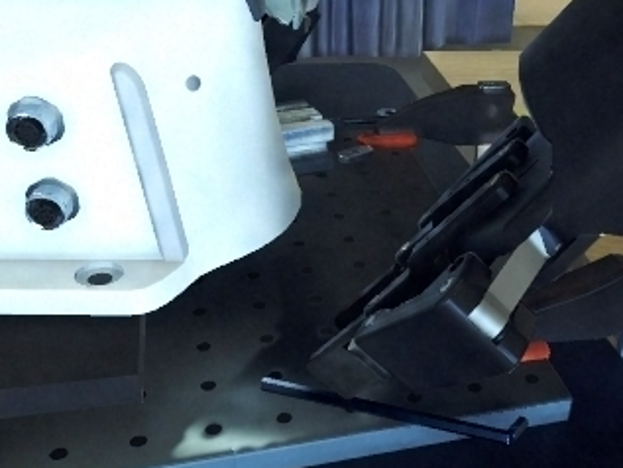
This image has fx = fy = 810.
Q1. What distance is point (181, 79) from the camera at?
A1. 12.2 in

Q2. From point (114, 219), how far is the hex key at (419, 417)?
A2. 5.3 in

Q3. How far away from the viewer does the hex key at (419, 417) sit?
A3. 11.8 in

Q4. Camera-to-point (114, 219) range?
A4. 12.8 in

Q5. Camera distance of point (576, 34)?
A5. 8.0 in

Q6. How far back from the lens is point (276, 445)?
A6. 11.7 in

Q7. How far does the camera sit from point (380, 398)?
A7. 12.5 in

